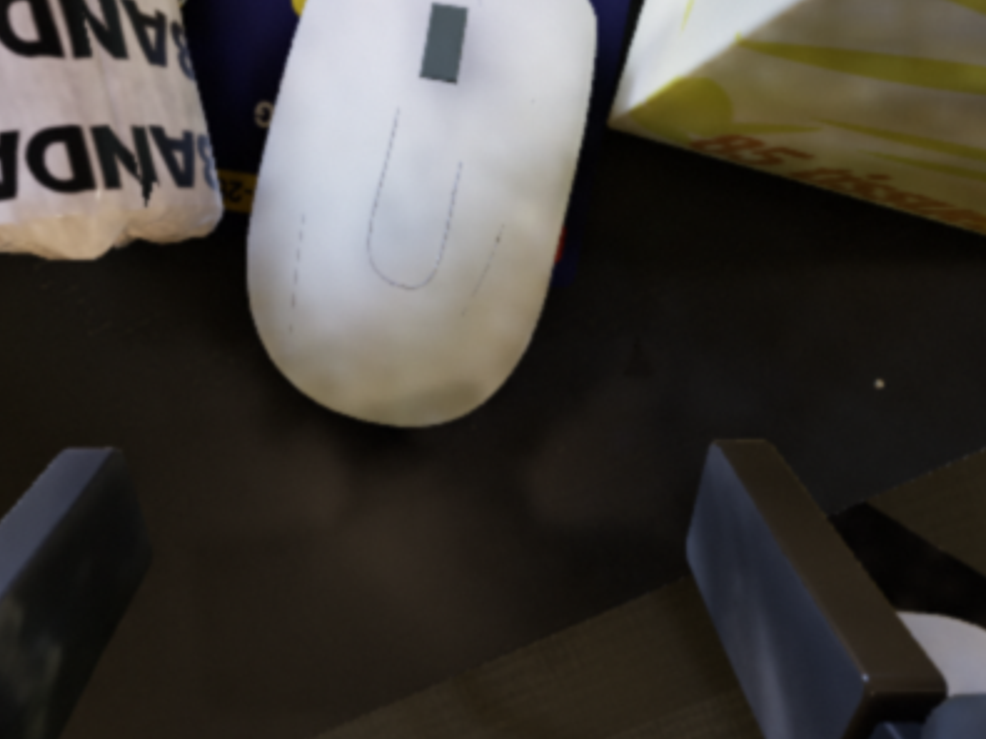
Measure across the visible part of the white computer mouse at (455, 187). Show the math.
Actual size ≈ 5.5 cm
Opposite edges: (267, 144), (563, 213)
Size in the image = √((563 - 267)² + (213 - 144)²) = 304 px
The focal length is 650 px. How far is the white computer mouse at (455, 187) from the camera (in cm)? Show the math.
Depth = focal length · actual size / size in the image = 650 · 5.5 / 304 = 11.8 cm
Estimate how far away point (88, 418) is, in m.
0.159
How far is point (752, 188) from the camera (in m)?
0.148
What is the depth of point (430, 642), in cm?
17.2
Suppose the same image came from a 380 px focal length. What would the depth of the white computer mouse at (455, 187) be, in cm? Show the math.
Depth = focal length · actual size / size in the image = 380 · 5.5 / 304 = 6.9 cm
